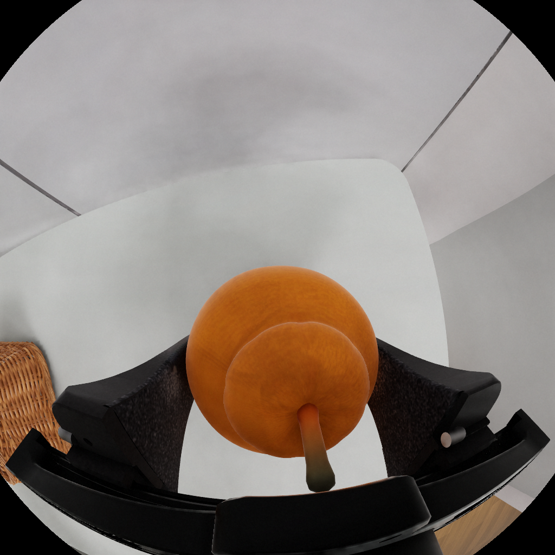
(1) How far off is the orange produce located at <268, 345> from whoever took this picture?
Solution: approximately 2.1 inches
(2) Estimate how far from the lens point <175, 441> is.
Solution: approximately 2.5 inches
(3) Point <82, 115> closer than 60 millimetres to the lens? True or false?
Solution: false
